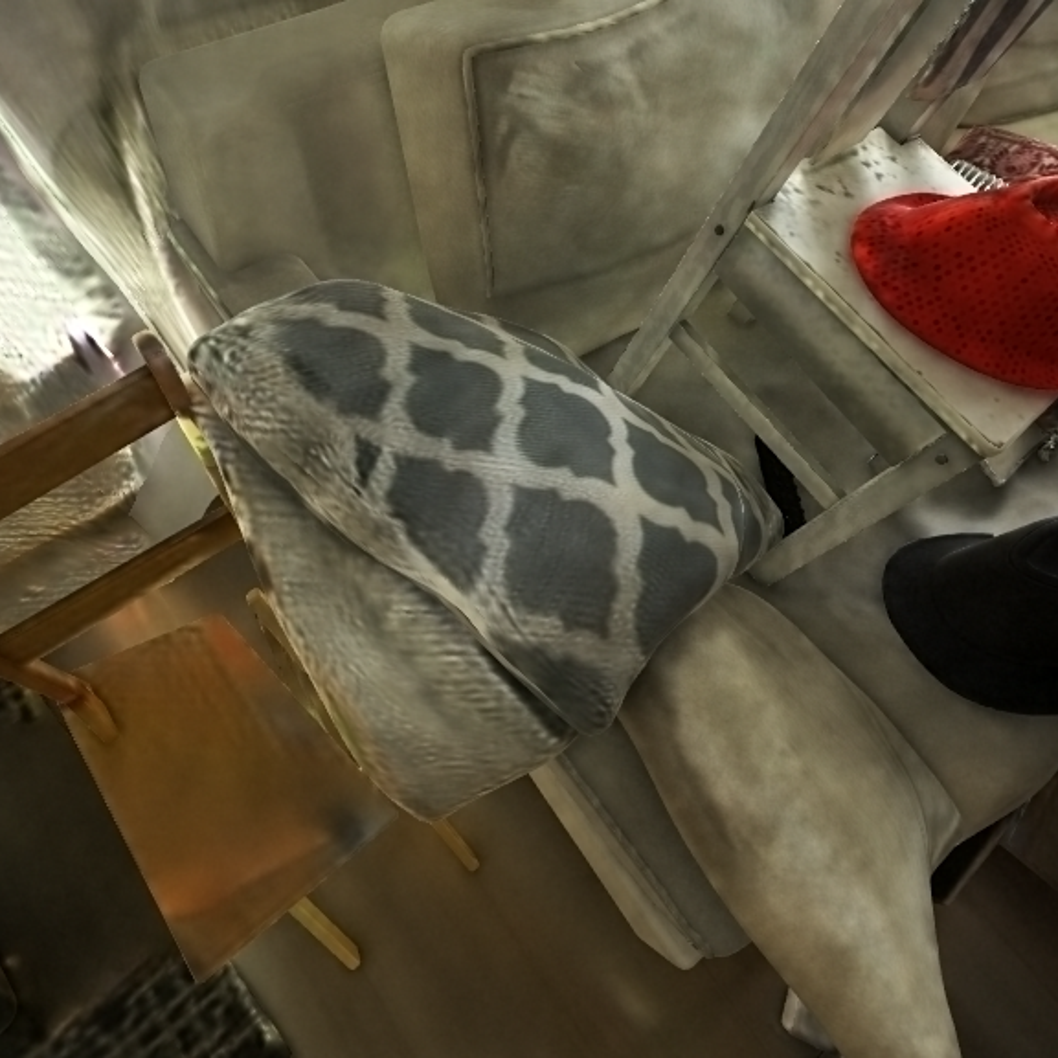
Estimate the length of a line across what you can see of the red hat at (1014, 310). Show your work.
Physical span ≈ 14.7 cm
Opposite edges: (1000, 187), (1023, 387)
Span in pixels = √((1023 - 1000)² + (387 - 187)²) = 201 px
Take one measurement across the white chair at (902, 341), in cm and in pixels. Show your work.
Physical span ≈ 28.7 cm
Opposite edges: (753, 146), (990, 457)
Span in pixels = √((990 - 753)² + (457 - 146)²) = 391 px
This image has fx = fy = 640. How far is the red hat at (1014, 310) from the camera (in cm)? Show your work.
Distance = focal length × physical span / span in pixels = 640 × 14.7 / 201 = 46.8 cm
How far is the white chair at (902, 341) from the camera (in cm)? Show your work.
Distance = focal length × physical span / span in pixels = 640 × 28.7 / 391 = 47.0 cm
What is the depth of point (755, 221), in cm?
50.5
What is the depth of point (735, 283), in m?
0.548
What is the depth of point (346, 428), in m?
0.435
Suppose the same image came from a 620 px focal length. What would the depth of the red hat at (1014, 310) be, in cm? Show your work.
Distance = focal length × physical span / span in pixels = 620 × 14.7 / 201 = 45.3 cm
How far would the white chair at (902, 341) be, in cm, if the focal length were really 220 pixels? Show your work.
Distance = focal length × physical span / span in pixels = 220 × 28.7 / 391 = 16.1 cm
